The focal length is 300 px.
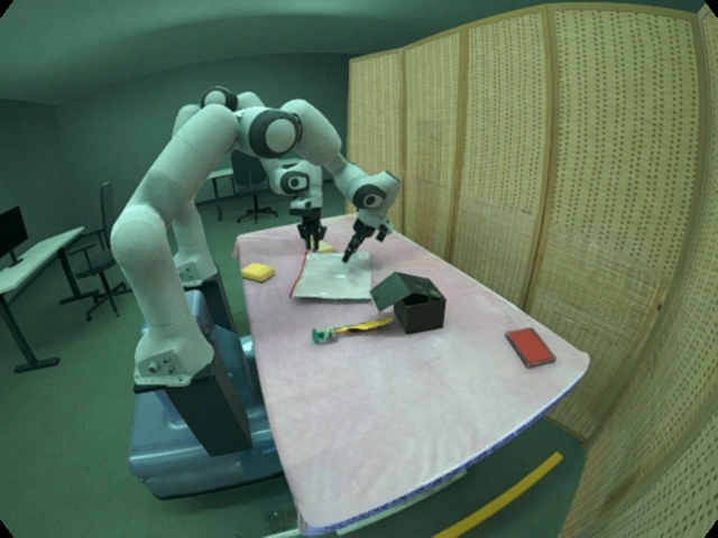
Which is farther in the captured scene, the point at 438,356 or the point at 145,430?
the point at 145,430

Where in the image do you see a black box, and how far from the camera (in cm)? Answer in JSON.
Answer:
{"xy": [411, 299], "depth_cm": 80.8}

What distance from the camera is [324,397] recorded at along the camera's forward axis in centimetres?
55.5

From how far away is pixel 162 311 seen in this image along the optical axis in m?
0.518

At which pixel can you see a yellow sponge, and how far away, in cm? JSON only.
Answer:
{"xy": [256, 274], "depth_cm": 98.1}

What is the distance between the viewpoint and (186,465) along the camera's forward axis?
0.703 m

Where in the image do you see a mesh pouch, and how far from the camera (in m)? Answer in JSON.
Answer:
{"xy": [336, 277], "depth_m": 0.982}

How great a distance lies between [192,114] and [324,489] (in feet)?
3.430

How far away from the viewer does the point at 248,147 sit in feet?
1.768

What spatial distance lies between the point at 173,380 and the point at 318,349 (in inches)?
13.89

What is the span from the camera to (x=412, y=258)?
43.78 inches

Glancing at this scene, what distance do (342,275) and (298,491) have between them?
27.54 inches

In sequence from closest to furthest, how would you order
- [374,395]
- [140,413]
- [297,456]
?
[297,456] → [374,395] → [140,413]

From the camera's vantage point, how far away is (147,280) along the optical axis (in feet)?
1.527

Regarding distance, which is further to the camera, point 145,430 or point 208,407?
point 145,430

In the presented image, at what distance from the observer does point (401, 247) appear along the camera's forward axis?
1.212m

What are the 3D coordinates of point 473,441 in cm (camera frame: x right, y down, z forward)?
(19.9, 29.9, 43.8)

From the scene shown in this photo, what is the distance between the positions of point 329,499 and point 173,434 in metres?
0.754

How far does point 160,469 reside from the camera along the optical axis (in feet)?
2.195

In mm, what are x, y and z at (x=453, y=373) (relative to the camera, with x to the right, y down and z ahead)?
(201, 222, 591)
